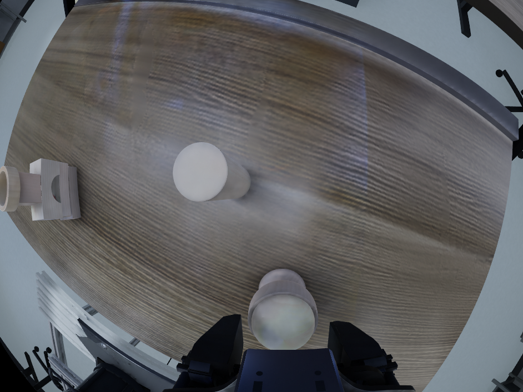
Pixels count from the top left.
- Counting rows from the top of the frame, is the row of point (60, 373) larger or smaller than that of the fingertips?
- Larger.
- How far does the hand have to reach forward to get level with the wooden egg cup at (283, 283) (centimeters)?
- About 2.9 centimeters.
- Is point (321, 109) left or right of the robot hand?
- Right.
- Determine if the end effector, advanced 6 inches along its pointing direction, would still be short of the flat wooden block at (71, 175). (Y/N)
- N.
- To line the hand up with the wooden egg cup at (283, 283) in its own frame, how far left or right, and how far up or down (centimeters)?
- Left 0.1 centimeters and up 2.1 centimeters.
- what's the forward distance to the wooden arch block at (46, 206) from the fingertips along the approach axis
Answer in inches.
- About 0.7 inches.
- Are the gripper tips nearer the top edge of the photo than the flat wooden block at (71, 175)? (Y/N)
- N.
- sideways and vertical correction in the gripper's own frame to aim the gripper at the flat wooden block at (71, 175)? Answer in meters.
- Left 0.248 meters and up 0.098 meters.
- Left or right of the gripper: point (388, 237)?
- Right.
